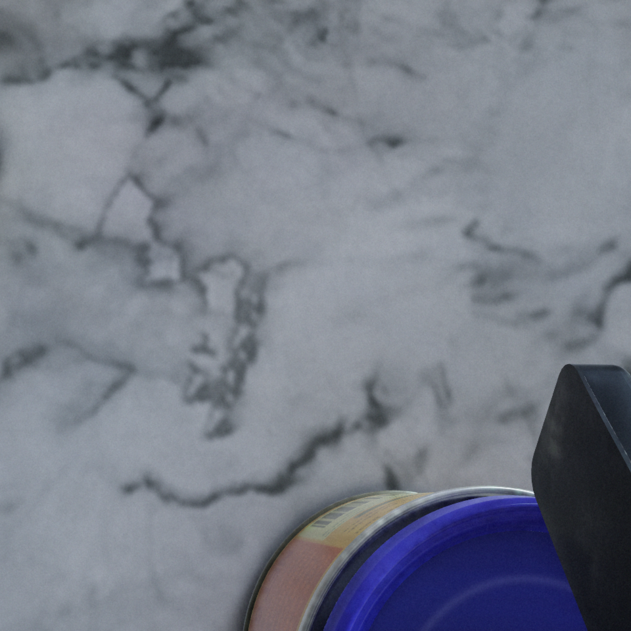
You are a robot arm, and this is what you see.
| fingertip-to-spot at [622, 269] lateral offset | right: 12.4 cm |
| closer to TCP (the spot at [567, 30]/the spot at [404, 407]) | the spot at [404, 407] |
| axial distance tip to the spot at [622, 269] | 12.3 cm |
